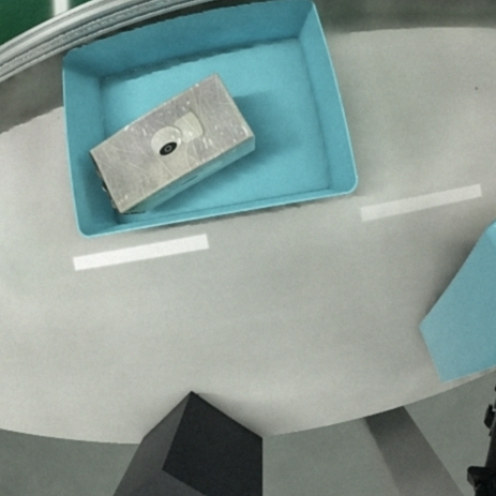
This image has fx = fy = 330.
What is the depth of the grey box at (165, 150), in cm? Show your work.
Physical span: about 17.1 cm
Edge pixels: (102, 187), (238, 109)
Apparent span = sqrt((238 - 102)^2 + (187 - 109)^2) = 157 px
Distance from the camera = focal length * physical span / apparent span = 330 * 17.1 / 157 = 35.9 cm
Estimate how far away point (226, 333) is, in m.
0.445
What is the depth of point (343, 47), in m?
0.416
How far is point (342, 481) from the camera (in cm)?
122.7
